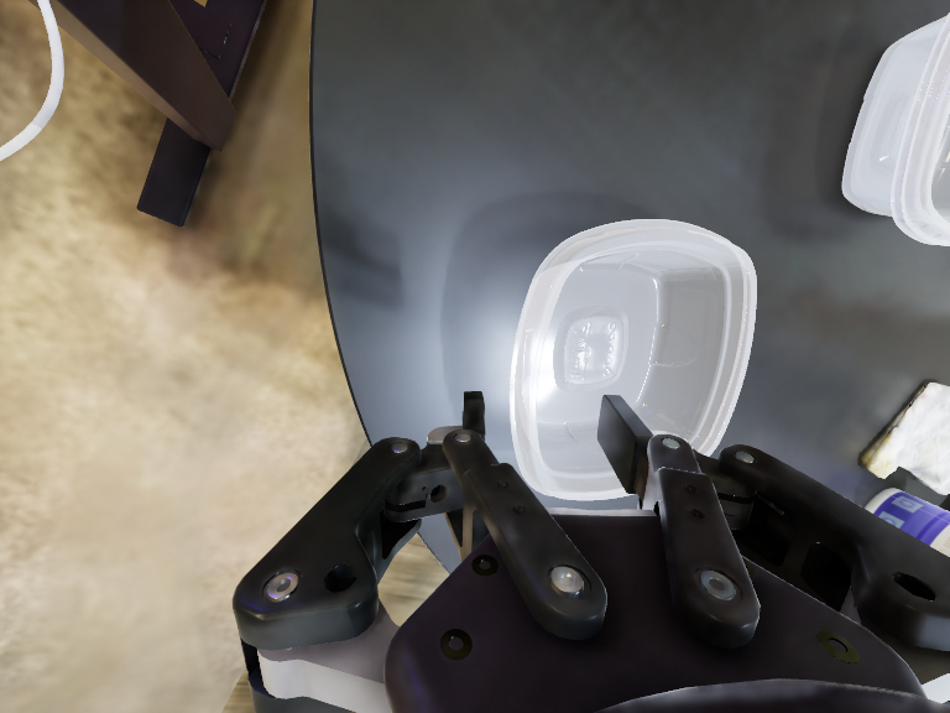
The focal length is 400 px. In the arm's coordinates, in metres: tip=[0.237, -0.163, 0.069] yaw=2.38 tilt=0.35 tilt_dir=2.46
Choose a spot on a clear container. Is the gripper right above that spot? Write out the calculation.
Clear container: pixel (880, 172)
Going straight down, the gripper lands at: (460, 348)
Offset right in the image ~ 0.331 m
Offset up in the image ~ 0.127 m
Image right, in the arm's axes = (cos(yaw), sin(yaw)) = (cos(2.38), sin(2.38)) = (-0.724, 0.690)
Image up, in the arm's axes = (-sin(yaw), cos(yaw)) = (-0.690, -0.724)
Move = offset right * image right + offset up * image up = 0.331 * (-0.724, 0.690) + 0.127 * (-0.690, -0.724) = (-0.327, 0.136) m
Target = tip + move = (0.237, -0.163) + (-0.327, 0.136) = (-0.090, -0.027) m
Distance to move = sqrt((-0.327)**2 + 0.136**2) = 0.354 m
Lined up (within 0.02 m)? 0.354 >= 0.02, so no
